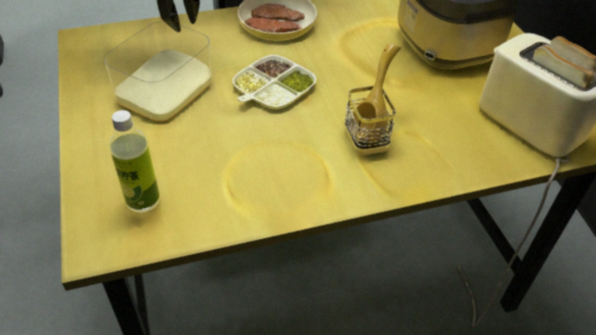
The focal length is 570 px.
distance from camera to the clear container at (189, 42) - 1.32 m
distance from camera to the bread slice at (562, 64) - 1.11 m
distance from camera to the brown wooden spoon at (373, 111) - 1.20 m
distance from camera to point (476, 83) - 1.37 m
distance from camera to the white divided dish at (251, 67) - 1.36 m
distance from camera to the white toaster at (546, 118) - 1.15 m
depth to point (405, 270) - 1.83 m
